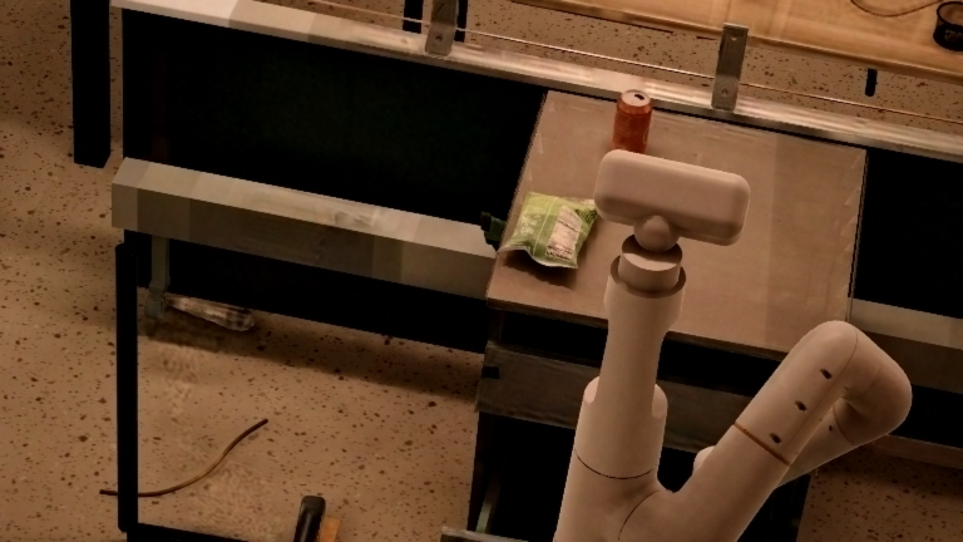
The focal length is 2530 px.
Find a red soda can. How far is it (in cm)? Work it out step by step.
Pixel: (628, 126)
Endpoints: (614, 118), (650, 123)
Size in pixels = sqrt((650 - 614)^2 + (123 - 118)^2) = 36 px
Actual size: about 6.7 cm
Depth = focal length * actual size / size in pixels = 2530 * 6.7 / 36 = 470.9 cm
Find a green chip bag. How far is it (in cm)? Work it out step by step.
Pixel: (551, 232)
Endpoints: (519, 218), (586, 237)
Size in pixels = sqrt((586 - 519)^2 + (237 - 218)^2) = 70 px
Actual size: about 12.3 cm
Depth = focal length * actual size / size in pixels = 2530 * 12.3 / 70 = 444.6 cm
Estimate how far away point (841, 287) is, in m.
4.452
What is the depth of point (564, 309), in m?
4.343
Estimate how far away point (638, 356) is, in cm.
386.1
